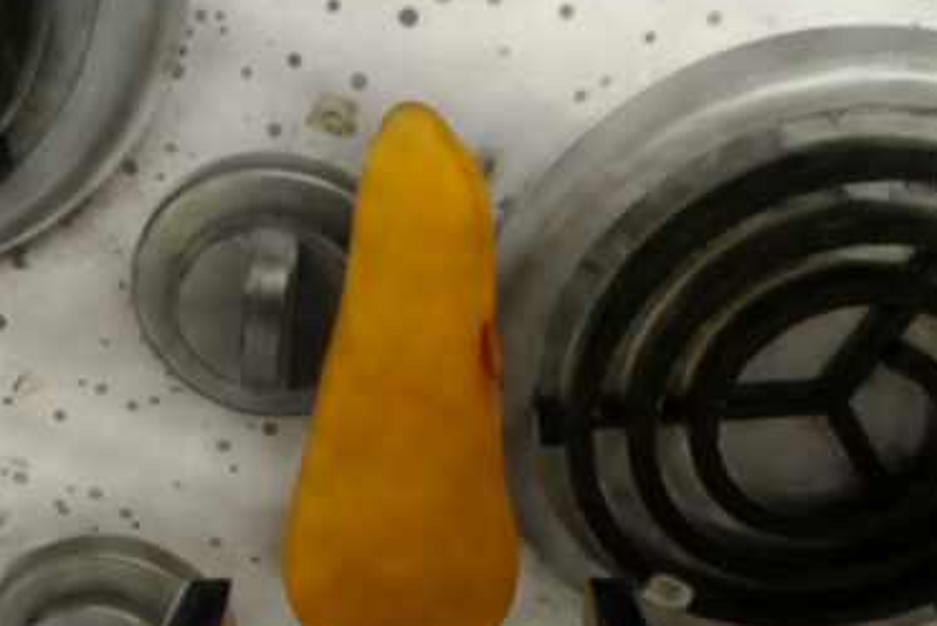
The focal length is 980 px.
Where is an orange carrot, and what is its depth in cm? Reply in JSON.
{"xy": [398, 416], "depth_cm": 15.7}
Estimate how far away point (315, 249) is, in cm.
17.0
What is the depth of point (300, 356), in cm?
18.0
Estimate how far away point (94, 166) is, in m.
0.166
